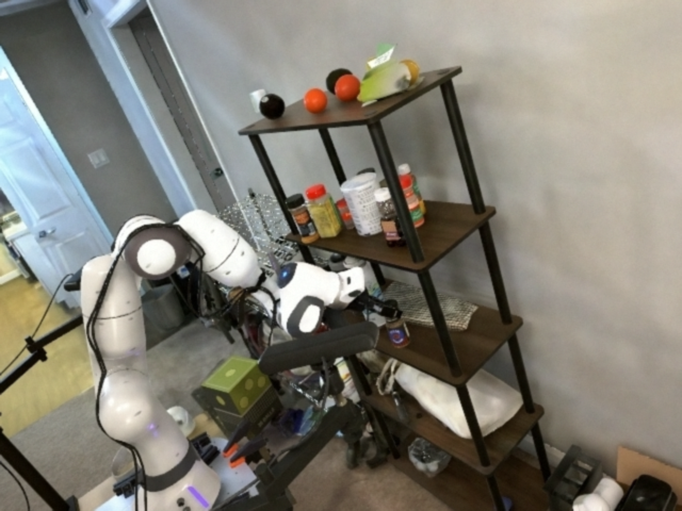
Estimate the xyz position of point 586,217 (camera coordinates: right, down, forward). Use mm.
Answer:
(578, -89, 1170)

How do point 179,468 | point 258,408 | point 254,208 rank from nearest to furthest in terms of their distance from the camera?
point 179,468
point 258,408
point 254,208

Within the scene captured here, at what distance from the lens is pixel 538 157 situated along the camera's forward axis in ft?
3.889

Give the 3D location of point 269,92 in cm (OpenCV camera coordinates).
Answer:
(-28.7, -65.2, 198.1)

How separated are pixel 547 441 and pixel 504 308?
70.6cm

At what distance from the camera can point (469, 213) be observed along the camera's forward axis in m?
1.249

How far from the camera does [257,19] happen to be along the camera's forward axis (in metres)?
1.789

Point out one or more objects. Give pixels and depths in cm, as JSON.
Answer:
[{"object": "seasoning bottle", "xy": [323, 219], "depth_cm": 139.9}]

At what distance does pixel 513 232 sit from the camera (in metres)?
1.370

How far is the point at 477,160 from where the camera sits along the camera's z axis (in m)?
1.334

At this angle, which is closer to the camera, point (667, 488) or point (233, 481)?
point (233, 481)

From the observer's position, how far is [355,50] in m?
1.481

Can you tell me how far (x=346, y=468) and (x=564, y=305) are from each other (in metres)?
1.170

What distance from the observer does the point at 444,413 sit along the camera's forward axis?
1.549 meters

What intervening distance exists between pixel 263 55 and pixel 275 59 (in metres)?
0.077

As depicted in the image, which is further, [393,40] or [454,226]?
[393,40]

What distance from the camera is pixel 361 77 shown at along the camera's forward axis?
1520 mm

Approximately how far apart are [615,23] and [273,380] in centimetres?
203.6
